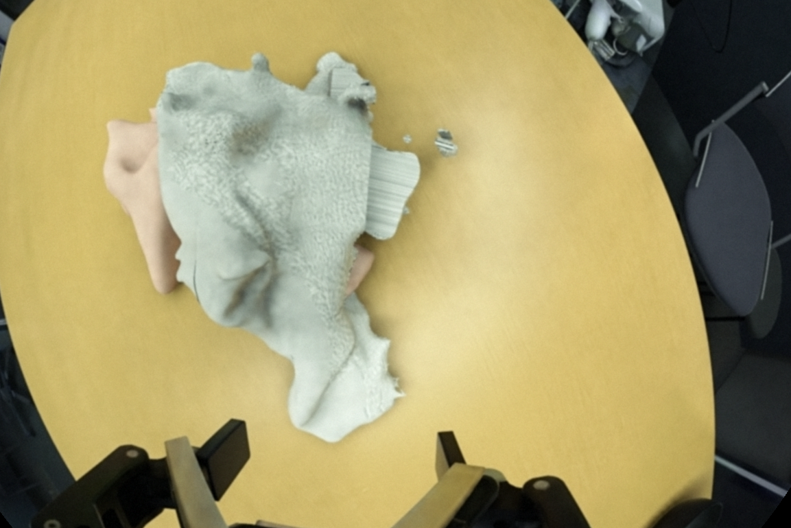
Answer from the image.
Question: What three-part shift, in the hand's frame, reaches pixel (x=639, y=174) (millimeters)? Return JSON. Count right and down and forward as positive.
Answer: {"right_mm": 304, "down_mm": -170, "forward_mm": 146}

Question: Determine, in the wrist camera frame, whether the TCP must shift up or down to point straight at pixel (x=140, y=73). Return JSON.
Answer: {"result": "up"}

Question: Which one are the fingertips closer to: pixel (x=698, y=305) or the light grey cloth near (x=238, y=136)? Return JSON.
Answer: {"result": "light grey cloth near (x=238, y=136)"}

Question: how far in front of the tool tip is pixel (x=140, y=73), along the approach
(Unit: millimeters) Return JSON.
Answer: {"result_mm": 132}

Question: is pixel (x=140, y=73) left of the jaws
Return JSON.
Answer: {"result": true}

